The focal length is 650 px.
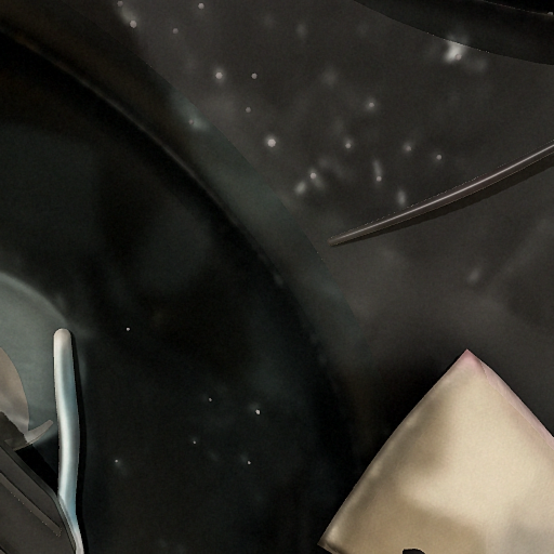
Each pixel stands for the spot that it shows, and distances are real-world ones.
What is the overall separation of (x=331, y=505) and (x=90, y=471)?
7.37 inches

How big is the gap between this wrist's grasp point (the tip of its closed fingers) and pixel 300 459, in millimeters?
237

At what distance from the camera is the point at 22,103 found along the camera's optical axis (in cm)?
29.8

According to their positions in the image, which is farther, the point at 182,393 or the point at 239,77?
the point at 182,393

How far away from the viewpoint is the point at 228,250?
0.305 m

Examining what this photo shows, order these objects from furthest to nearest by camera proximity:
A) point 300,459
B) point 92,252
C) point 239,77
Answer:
point 92,252
point 300,459
point 239,77

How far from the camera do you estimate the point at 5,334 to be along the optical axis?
15.88 inches

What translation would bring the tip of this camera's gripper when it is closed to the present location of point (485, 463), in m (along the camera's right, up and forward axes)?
(0.065, -0.010, 0.104)

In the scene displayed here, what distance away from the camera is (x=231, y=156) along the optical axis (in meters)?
0.200

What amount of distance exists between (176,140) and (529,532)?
0.174 meters

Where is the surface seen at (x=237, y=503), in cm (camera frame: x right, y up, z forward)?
(-2.3, -13.4, 38.4)

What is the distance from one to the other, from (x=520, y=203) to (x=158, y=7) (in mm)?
131

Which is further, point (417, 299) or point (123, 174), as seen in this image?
point (123, 174)

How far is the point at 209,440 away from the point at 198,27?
263 mm

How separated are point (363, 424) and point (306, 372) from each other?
6.3 centimetres

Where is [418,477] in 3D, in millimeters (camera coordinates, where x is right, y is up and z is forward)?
(46, -65, 211)

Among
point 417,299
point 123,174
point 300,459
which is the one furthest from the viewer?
point 300,459

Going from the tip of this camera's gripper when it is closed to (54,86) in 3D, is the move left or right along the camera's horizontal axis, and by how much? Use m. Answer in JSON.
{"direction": "left", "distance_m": 0.096}

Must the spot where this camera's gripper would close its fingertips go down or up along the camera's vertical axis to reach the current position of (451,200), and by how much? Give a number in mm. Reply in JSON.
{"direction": "up", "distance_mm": 74}

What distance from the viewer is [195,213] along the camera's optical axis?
0.304m

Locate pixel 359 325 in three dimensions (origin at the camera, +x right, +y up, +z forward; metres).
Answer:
(0.028, -0.017, 0.222)

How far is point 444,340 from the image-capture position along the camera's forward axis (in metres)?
0.228

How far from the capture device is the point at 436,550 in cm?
21.6

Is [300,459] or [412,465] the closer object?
[412,465]

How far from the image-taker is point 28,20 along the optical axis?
7.24 inches

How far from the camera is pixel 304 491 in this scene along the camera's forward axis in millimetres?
338

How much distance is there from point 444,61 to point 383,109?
2.4 cm
